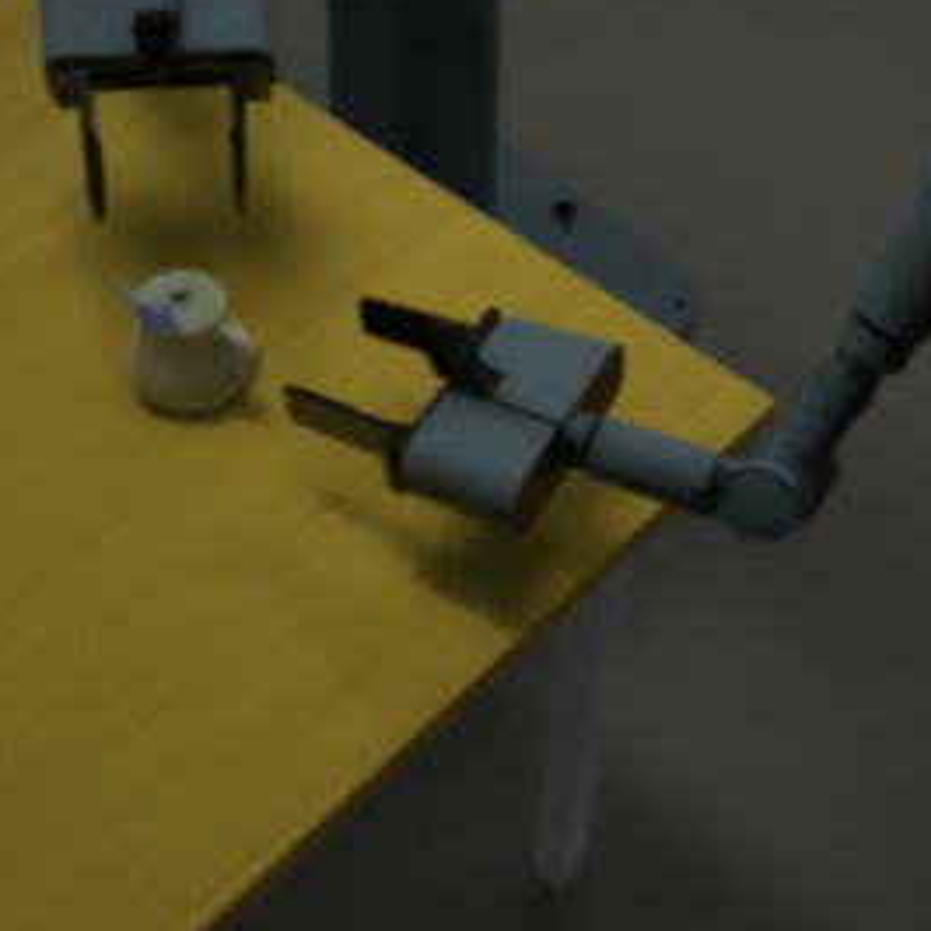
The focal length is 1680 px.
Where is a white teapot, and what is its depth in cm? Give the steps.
Pixel: (211, 379)
Edge pixels: (130, 339), (261, 373)
Size in the image = √((261 - 130)² + (373 - 339)²) = 135 px
Physical size ≈ 9.5 cm
Distance = focal length × physical size / size in the image = 1680 × 9.5 / 135 = 118.2 cm
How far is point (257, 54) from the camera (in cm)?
115.4
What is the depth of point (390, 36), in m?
1.514
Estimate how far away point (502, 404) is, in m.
1.066
